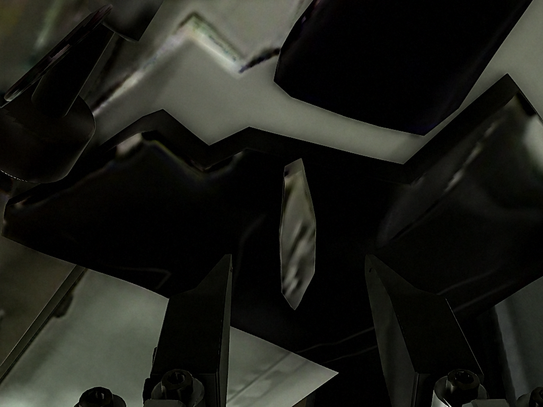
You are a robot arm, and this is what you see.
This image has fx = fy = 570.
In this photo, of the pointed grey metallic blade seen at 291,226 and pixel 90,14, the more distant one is the pointed grey metallic blade seen at 291,226.
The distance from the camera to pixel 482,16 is 5.9 inches.
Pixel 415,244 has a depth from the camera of 7.4 inches.
